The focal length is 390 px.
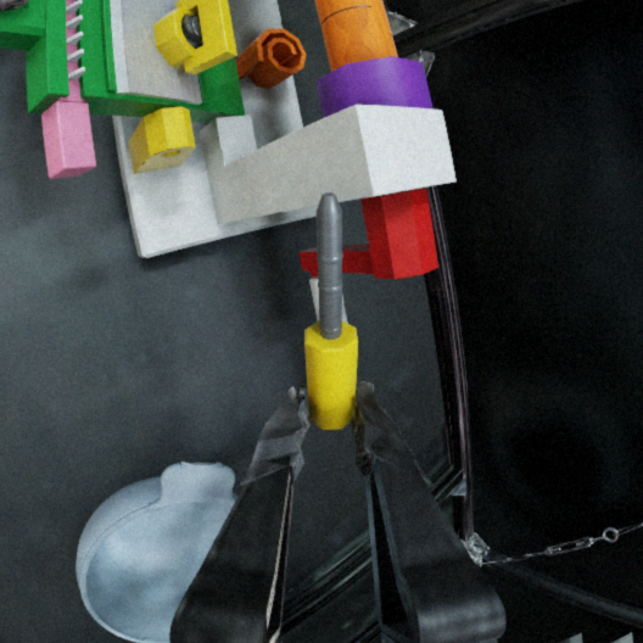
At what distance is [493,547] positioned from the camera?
44.9 cm

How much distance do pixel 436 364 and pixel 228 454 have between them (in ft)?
0.714

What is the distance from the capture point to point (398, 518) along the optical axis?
0.271 feet

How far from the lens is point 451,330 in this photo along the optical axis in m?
0.343

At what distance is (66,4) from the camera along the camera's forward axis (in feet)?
0.263

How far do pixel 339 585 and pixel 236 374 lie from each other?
0.232m

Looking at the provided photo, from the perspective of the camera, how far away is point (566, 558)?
349mm

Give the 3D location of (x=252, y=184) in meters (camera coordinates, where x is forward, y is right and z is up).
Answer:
(0.158, -0.030, 0.058)

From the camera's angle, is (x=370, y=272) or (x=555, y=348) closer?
(x=370, y=272)

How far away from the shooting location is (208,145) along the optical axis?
180 millimetres

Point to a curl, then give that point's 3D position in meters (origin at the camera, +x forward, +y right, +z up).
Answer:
(266, 72), at (0.184, -0.031, 0.138)

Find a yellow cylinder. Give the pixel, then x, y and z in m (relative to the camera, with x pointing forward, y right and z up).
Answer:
[326, 375], at (0.103, 0.001, -0.014)

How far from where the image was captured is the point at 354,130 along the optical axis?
10.3cm

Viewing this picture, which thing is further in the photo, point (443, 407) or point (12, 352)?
point (443, 407)

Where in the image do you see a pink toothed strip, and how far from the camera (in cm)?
(59,128), 9.1 cm

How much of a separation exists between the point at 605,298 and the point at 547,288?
50 millimetres

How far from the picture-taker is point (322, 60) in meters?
0.242

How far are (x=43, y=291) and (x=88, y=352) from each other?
4.0 centimetres

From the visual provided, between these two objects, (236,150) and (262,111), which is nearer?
(236,150)

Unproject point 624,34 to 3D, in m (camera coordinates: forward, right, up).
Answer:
(0.141, 0.193, 0.169)
